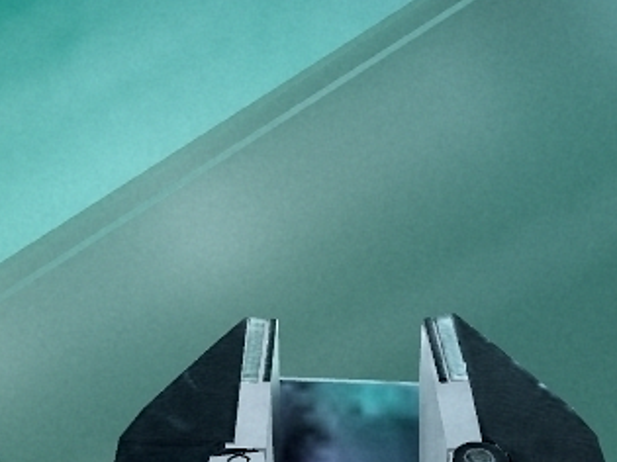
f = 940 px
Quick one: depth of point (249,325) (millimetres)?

169 mm

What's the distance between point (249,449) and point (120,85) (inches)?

4.7 in

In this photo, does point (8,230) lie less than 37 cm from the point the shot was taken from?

yes

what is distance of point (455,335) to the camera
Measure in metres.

0.165 m

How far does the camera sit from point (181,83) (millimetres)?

228 mm

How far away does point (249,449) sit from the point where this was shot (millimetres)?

138 mm

